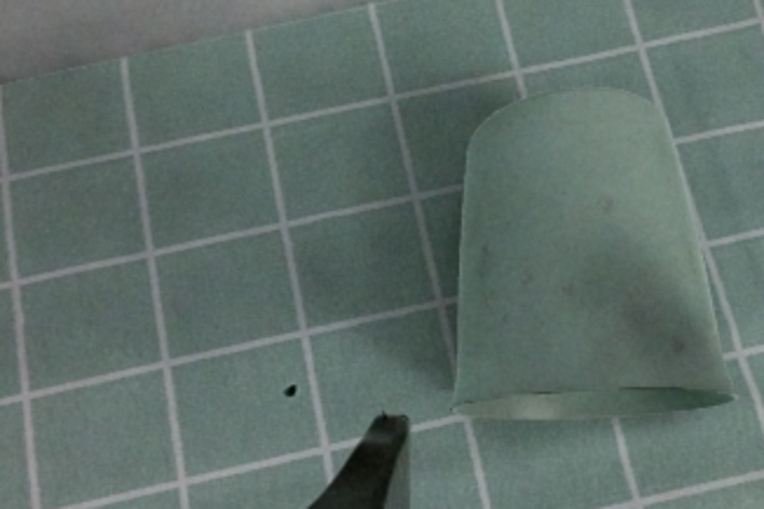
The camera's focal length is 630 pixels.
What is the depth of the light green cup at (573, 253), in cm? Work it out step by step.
Actual span ~ 6.3 cm
Opposite edges: (459, 253), (703, 253)
Span in pixels = 703 - 459 = 244 px
Depth = focal length * actual span / span in pixels = 630 * 6.3 / 244 = 16.3 cm
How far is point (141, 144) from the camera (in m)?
0.230
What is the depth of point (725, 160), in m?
0.227
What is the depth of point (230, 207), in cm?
22.4
